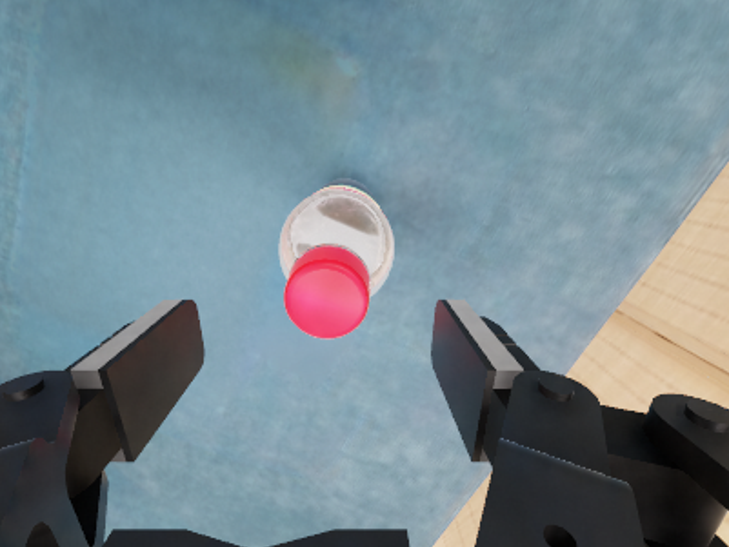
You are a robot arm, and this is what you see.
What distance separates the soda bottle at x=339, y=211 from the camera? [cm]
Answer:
15.9 centimetres
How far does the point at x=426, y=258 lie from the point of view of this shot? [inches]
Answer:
14.4 inches
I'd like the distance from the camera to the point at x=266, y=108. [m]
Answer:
0.318 metres
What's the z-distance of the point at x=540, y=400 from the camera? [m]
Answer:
0.053 metres
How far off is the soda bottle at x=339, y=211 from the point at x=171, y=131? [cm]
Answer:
25.5 centimetres
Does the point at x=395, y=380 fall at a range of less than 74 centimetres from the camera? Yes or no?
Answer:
yes
